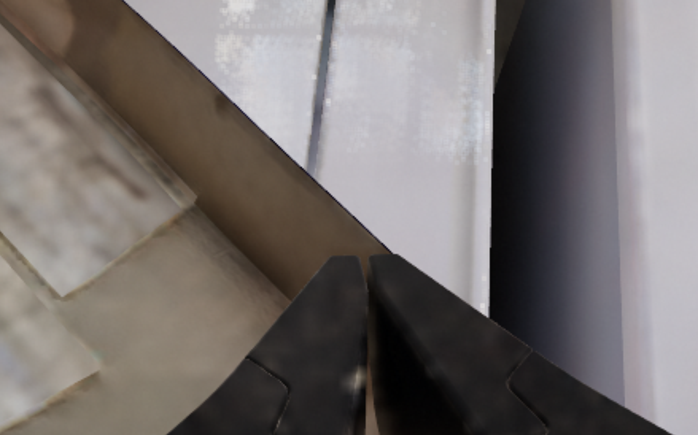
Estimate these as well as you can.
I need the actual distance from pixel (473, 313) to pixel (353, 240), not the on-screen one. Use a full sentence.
Measured in 3D, the distance from pixel (473, 313) to pixel (353, 240) is 9.4 centimeters.
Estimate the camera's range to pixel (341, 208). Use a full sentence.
The distance from the camera to pixel (341, 208) is 18.0 centimeters.
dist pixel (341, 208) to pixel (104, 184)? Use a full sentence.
The direct distance between pixel (341, 208) and pixel (104, 184) works out to 5.7 centimeters.
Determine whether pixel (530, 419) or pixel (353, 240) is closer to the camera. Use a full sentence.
Weighing pixel (530, 419) against pixel (353, 240) for camera distance, the nearer is pixel (530, 419).
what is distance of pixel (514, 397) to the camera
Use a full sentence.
From the viewpoint of this photo, pixel (514, 397) is 6.9 centimeters away.
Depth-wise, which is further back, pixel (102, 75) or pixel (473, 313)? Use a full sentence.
Seen from the camera, of pixel (102, 75) and pixel (473, 313) the further one is pixel (102, 75).
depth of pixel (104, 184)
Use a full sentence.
Pixel (104, 184) sits 19.1 centimeters from the camera.
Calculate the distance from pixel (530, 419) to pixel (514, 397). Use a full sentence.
The direct distance between pixel (530, 419) and pixel (514, 397) works out to 0.4 centimeters.
